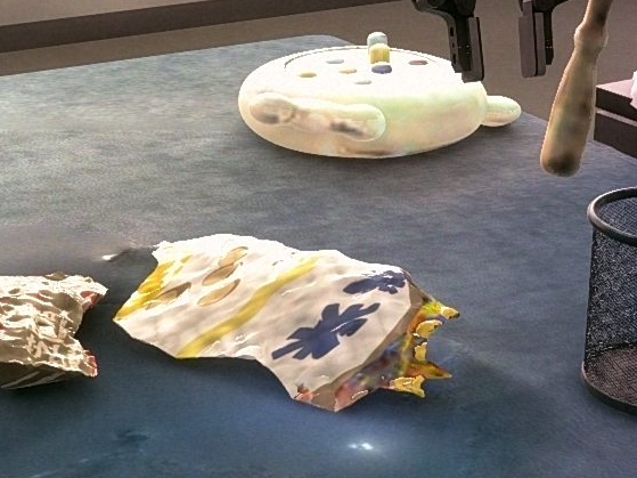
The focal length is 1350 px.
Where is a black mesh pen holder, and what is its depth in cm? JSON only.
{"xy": [610, 383], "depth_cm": 72.7}
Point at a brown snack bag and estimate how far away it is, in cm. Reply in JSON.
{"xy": [27, 316], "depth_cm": 75.5}
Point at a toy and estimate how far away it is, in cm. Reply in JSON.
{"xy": [327, 113], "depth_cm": 105.5}
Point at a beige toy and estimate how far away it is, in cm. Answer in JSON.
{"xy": [565, 137], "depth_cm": 70.8}
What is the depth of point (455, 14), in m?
0.804
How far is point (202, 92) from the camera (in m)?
1.297
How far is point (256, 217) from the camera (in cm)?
98.3
